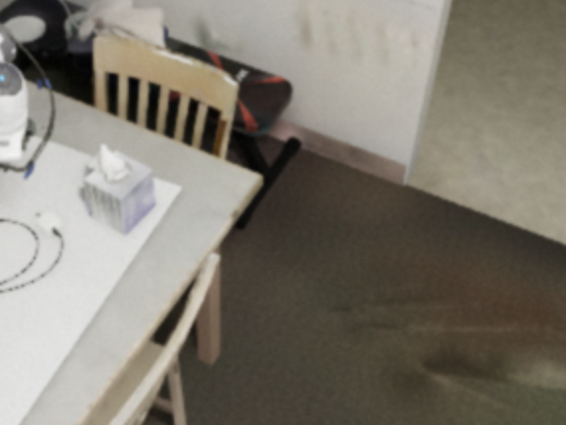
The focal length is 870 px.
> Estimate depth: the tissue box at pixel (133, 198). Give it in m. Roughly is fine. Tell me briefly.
2.0 m, roughly.
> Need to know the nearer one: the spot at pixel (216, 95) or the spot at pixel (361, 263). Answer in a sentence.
The closer one is the spot at pixel (216, 95).
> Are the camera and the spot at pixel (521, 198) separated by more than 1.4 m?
Yes.
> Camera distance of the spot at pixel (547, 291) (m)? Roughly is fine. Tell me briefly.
Estimated at 3.0 m.
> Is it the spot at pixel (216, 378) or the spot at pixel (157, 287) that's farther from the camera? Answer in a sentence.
That would be the spot at pixel (216, 378).
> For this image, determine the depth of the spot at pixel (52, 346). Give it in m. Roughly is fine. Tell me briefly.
Approximately 1.9 m.
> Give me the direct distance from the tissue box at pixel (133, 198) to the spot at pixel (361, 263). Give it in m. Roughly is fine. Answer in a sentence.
My estimate is 1.2 m.
